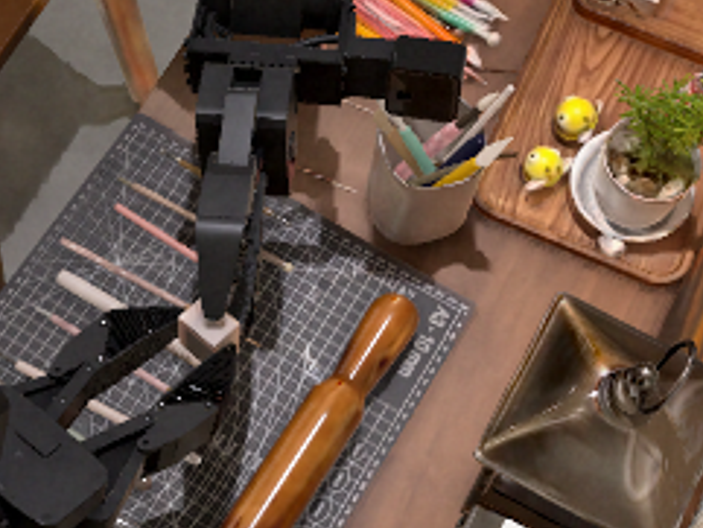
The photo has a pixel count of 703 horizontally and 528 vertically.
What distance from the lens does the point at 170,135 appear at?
1.043 meters

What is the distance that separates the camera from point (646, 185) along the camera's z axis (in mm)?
987

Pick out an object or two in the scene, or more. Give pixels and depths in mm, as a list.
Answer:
- bronze lantern (608, 439): 770 mm
- potted plant (657, 147): 1007 mm

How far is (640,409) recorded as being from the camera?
726 mm

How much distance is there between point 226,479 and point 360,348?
130 millimetres

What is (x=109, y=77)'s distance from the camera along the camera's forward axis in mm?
1917

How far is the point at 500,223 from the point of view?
3.389 ft

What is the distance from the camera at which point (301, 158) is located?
1048 millimetres

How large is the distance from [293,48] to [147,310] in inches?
7.89

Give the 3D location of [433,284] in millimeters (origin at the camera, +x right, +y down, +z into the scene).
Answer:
(60, 15, 1011)

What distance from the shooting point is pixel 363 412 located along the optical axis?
966 millimetres

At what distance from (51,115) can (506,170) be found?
3.283 ft

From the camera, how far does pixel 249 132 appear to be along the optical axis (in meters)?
0.776

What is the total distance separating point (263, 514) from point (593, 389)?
24.5 centimetres

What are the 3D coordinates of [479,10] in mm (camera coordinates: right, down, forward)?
(103, -205, 1109)
